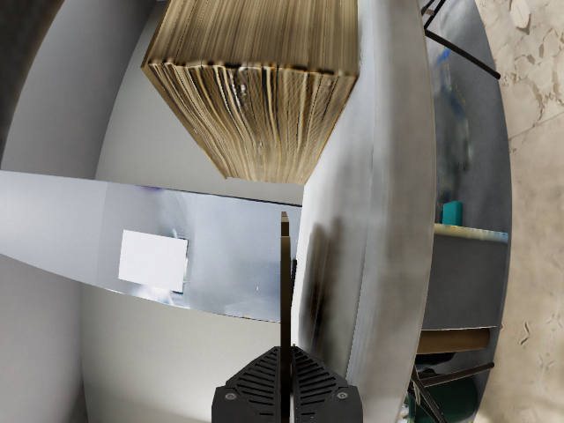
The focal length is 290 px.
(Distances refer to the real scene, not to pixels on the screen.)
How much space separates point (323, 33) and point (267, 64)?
0.070m

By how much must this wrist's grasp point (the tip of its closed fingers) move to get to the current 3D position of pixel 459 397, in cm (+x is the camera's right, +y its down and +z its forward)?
(61.2, 55.1, 56.4)

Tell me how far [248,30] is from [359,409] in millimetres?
305

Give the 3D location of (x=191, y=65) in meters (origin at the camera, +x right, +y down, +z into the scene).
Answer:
(-0.084, -0.136, 0.236)

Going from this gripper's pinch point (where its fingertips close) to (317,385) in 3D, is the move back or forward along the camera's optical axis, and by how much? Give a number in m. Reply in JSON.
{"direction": "back", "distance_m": 0.038}

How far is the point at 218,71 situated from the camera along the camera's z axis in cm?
24.7

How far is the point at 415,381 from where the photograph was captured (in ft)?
1.430

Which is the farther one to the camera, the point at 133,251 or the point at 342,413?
the point at 133,251

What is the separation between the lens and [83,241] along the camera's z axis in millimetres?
760

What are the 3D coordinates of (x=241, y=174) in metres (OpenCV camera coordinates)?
(-0.097, -0.090, 0.685)

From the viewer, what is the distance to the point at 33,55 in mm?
70

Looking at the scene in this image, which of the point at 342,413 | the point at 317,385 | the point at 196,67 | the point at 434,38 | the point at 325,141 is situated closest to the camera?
the point at 342,413

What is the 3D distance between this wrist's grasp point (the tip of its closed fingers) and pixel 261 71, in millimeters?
241

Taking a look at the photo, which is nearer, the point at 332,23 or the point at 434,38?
the point at 332,23

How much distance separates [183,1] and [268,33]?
11.1 centimetres

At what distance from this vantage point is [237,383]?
0.116 m

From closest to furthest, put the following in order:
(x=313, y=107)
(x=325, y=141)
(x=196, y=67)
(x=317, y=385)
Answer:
1. (x=317, y=385)
2. (x=196, y=67)
3. (x=313, y=107)
4. (x=325, y=141)

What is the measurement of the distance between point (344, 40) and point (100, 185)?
832mm

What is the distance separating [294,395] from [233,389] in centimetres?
2.8

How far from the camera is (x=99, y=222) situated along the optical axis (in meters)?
0.767

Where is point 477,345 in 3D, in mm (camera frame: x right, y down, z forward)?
(683, 467, 770)

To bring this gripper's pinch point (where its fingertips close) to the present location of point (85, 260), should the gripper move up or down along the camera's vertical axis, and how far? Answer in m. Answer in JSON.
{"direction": "down", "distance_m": 0.064}

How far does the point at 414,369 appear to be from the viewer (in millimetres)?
433

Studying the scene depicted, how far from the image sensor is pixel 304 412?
9.6 centimetres

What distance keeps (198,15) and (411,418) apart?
1.045 metres

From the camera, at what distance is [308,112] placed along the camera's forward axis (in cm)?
32.7

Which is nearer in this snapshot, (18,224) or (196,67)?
(196,67)
